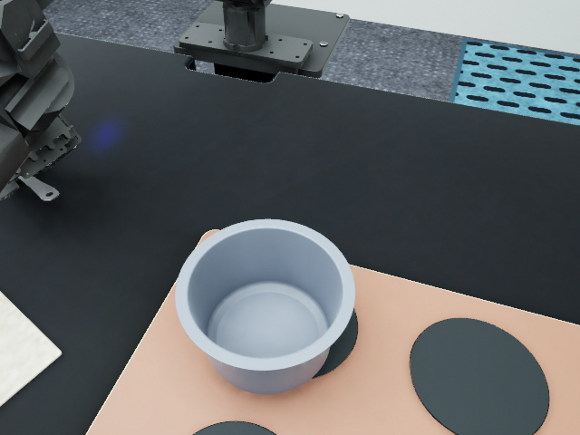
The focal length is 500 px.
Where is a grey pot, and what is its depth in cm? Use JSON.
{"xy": [275, 330], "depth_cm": 41.6}
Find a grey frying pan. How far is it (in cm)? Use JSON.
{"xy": [34, 182], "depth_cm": 50.6}
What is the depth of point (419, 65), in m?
2.144
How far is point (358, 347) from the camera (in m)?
0.410
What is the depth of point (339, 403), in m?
0.378
